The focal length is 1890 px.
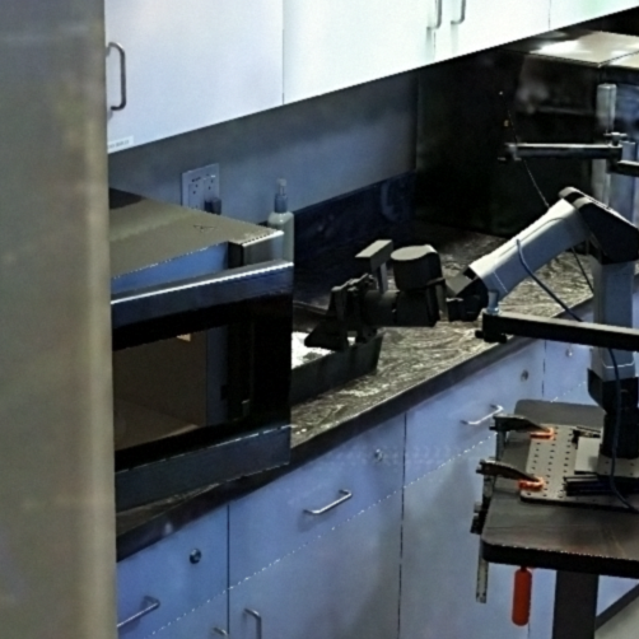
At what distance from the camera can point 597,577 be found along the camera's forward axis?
3.11 meters

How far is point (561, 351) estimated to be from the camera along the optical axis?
3.74m

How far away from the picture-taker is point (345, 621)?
328.3 cm

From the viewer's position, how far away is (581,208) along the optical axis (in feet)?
9.33

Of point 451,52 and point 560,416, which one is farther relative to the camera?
point 451,52

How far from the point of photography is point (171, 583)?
284.5 centimetres

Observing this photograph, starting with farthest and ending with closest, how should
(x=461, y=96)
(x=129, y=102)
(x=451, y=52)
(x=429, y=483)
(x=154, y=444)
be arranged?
1. (x=461, y=96)
2. (x=451, y=52)
3. (x=429, y=483)
4. (x=129, y=102)
5. (x=154, y=444)

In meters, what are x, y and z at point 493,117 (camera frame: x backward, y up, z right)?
(-4.059, 0.434, 0.374)

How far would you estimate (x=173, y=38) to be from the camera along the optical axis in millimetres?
3009

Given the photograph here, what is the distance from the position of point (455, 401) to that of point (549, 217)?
2.094ft

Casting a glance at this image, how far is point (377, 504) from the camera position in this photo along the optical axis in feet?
10.79

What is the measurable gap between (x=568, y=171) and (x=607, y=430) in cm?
107.5

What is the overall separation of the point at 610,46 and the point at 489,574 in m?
1.18

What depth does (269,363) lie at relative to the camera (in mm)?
2817

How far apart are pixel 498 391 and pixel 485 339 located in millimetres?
1201

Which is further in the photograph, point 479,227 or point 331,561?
point 479,227

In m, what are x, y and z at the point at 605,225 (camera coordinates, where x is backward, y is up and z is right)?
(-2.862, 0.142, 0.433)

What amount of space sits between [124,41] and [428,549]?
3.717 ft

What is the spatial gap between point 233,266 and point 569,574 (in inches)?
30.41

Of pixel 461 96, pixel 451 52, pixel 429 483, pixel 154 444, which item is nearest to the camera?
pixel 154 444

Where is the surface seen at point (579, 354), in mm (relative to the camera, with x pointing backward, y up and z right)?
(-3810, -71, 526)

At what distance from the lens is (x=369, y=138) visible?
13.418 feet

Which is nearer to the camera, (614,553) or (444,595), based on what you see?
(614,553)
